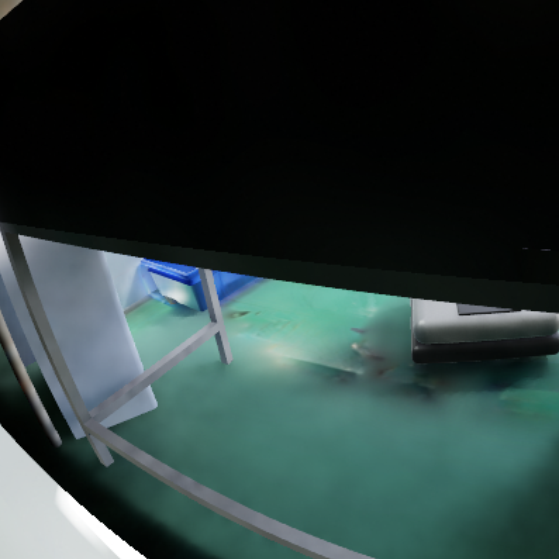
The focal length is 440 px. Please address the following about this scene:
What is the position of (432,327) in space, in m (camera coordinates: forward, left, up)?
(1.238, -0.451, -0.149)

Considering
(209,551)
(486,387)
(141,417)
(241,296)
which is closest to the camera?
(209,551)

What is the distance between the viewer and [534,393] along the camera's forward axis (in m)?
1.109

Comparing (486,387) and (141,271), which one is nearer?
(486,387)

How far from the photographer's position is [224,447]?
117.2 centimetres

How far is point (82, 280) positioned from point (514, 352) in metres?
1.269

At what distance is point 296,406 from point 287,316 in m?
0.550

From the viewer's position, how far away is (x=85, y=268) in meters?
1.107

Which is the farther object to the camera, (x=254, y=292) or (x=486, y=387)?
(x=254, y=292)

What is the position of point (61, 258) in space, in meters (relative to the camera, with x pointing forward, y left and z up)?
(1.064, 0.579, 0.043)

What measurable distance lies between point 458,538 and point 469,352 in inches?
23.34

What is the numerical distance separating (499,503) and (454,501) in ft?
0.349

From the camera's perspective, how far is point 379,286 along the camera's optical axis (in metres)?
0.364

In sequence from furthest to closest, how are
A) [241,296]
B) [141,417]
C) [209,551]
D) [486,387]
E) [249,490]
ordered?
[241,296] > [141,417] > [486,387] > [249,490] > [209,551]

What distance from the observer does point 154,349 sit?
5.534 ft

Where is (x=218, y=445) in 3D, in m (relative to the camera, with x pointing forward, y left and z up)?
(1.179, 0.169, -0.475)

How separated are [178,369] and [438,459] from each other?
3.106ft

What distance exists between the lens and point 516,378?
1189mm

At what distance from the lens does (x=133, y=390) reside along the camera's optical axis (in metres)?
1.187

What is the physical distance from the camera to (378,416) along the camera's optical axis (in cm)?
119.1

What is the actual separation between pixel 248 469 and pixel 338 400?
0.351 metres

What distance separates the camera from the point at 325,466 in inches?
41.62

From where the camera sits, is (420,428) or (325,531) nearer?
(325,531)
